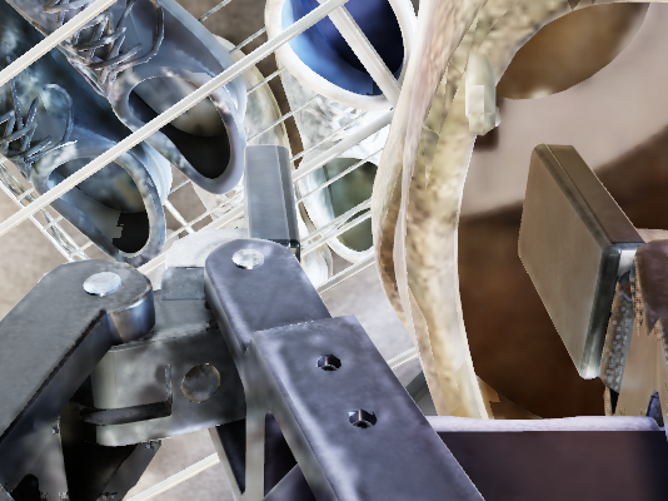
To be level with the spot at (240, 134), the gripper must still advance 16.2 inches.
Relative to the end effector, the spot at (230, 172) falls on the left.
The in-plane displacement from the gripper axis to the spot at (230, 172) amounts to 1.3 inches to the left and 6.9 inches down.
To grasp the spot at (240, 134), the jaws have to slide left.
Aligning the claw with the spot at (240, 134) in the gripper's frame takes 1.0 inches to the left and 6.0 inches down.
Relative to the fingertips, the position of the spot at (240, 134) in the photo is higher.
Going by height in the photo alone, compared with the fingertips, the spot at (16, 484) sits lower.
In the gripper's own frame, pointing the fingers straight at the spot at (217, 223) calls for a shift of 1.4 inches to the left and 1.4 inches down.
